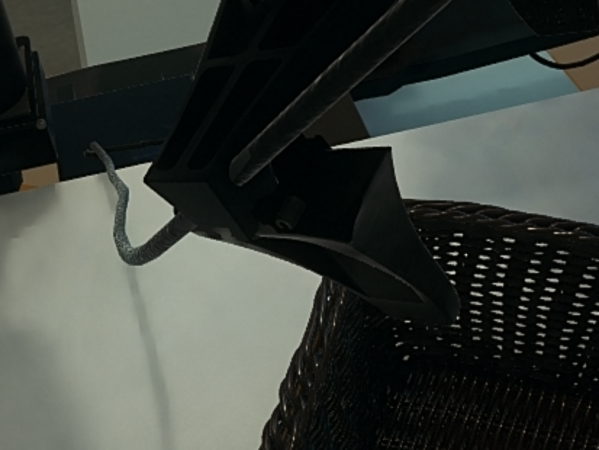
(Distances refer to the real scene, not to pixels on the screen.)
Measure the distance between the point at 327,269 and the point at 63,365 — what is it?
0.328m

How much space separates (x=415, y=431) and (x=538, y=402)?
0.212 feet

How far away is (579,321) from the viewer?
18.30 inches

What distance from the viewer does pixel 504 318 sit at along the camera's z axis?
47.3cm

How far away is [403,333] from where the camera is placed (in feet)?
1.610

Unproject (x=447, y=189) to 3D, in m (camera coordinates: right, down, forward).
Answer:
(0.095, -0.022, 0.609)

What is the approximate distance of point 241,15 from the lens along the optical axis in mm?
223

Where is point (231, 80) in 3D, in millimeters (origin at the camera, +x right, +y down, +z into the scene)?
(-15, -31, 196)

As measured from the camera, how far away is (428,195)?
0.606 metres

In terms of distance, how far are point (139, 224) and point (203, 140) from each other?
1.375 ft

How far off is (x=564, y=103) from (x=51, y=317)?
1.256 ft

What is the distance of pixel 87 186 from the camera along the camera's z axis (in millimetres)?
625

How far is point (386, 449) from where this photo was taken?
1.510 ft

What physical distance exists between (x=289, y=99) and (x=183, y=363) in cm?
35.4

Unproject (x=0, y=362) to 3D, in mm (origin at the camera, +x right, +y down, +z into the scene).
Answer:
(-180, 82, 523)

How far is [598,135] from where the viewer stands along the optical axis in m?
0.638

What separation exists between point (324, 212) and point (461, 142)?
18.39 inches

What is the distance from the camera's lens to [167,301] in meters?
0.552
